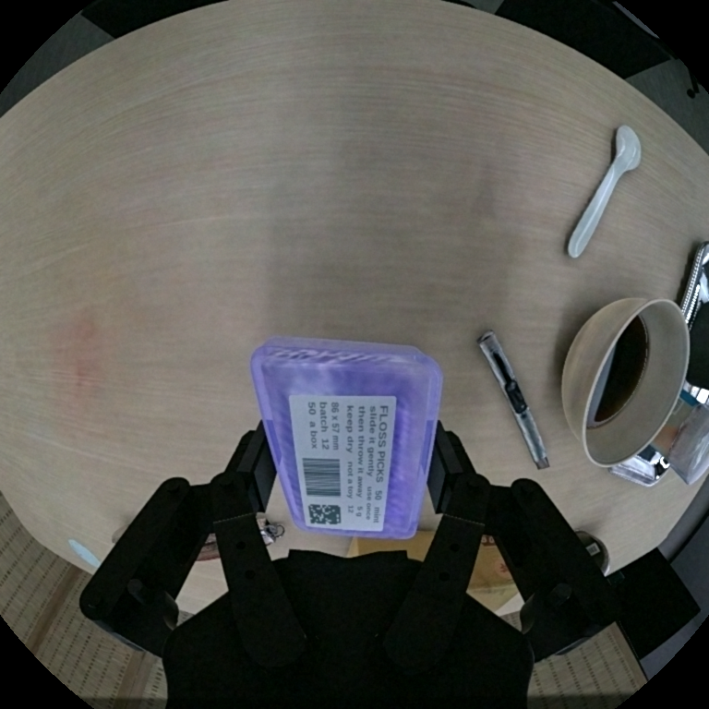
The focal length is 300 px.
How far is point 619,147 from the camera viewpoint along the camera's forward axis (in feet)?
0.40

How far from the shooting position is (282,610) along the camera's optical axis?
0.04 m

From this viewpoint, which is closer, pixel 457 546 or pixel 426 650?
pixel 426 650

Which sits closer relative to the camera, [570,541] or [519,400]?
[570,541]

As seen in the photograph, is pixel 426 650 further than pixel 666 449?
No

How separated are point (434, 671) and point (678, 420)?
315mm

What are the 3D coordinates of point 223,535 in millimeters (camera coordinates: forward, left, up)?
(62, 33, -46)

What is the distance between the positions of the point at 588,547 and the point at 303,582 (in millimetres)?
380

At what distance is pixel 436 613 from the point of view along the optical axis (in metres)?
0.04

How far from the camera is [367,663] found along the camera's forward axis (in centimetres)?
3.8

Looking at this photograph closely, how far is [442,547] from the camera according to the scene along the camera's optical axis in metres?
0.06

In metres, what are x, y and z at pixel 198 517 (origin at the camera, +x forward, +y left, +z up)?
(0.081, 0.052, -0.054)

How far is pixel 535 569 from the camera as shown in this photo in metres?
0.06

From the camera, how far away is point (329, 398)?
3.97 inches

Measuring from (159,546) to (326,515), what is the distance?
0.249 feet

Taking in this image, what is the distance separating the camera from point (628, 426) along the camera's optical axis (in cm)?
16.5

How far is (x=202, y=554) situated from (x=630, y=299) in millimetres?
403
